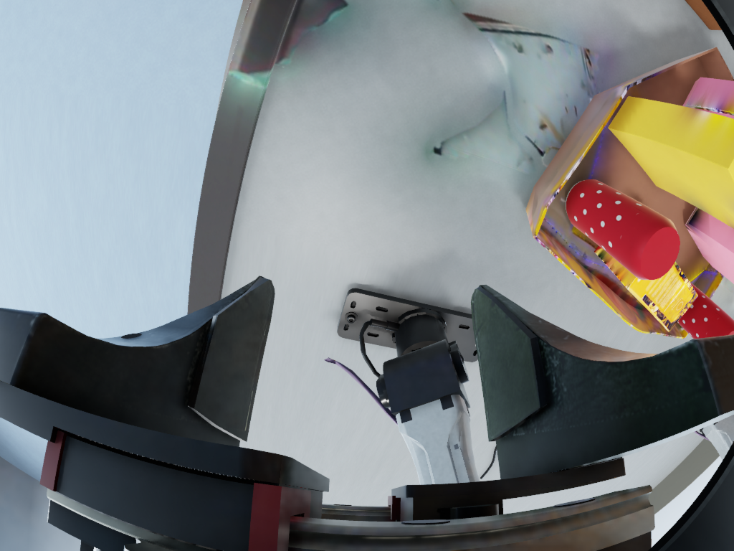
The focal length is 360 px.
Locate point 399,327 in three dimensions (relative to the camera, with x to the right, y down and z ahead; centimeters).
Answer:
(3.9, 6.2, 42.8)

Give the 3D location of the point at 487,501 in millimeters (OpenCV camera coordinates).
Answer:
(27, 51, 67)

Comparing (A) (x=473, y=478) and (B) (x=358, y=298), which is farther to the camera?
(B) (x=358, y=298)

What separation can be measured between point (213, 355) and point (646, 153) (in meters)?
0.394

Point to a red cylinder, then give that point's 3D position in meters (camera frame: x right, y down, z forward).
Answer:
(654, 253), at (0.230, -0.017, 0.222)

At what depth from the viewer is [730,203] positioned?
184mm

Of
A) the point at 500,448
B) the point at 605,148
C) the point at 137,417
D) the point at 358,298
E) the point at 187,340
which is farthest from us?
the point at 358,298

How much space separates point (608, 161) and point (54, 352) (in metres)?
0.434

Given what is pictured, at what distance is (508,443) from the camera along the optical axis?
10.7cm

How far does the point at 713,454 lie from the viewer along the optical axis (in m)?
0.682

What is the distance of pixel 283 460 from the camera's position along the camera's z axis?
0.032 m

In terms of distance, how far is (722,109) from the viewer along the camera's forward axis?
0.208 meters

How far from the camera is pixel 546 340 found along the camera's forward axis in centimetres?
8.6

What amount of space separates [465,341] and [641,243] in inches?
10.72

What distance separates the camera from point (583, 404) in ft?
0.216

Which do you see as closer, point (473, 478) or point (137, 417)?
point (137, 417)

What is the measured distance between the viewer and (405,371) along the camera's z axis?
0.327 meters

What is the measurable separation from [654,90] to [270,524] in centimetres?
46.6

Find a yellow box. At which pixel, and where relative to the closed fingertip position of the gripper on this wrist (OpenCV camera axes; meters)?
(689,148), offset (0.253, -0.102, 0.044)
